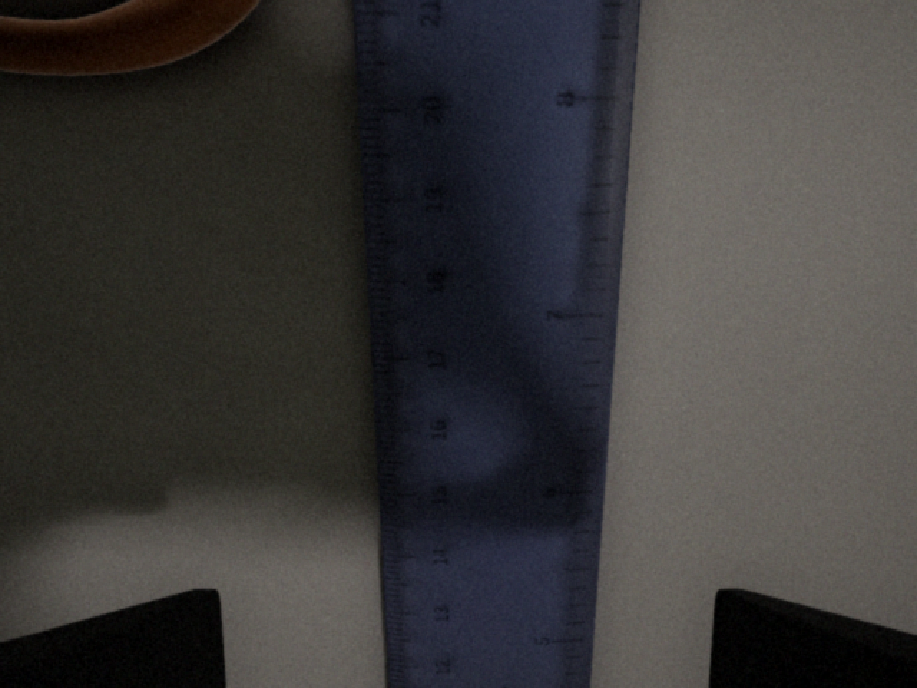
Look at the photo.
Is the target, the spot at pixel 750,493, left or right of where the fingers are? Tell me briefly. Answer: I'd say right.
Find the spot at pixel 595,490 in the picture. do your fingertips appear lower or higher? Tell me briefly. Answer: In the picture, the fingertips appear lower than the spot at pixel 595,490.
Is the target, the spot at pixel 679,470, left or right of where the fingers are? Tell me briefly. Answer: I'd say right.
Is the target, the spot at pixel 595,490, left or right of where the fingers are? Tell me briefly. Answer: I'd say right.
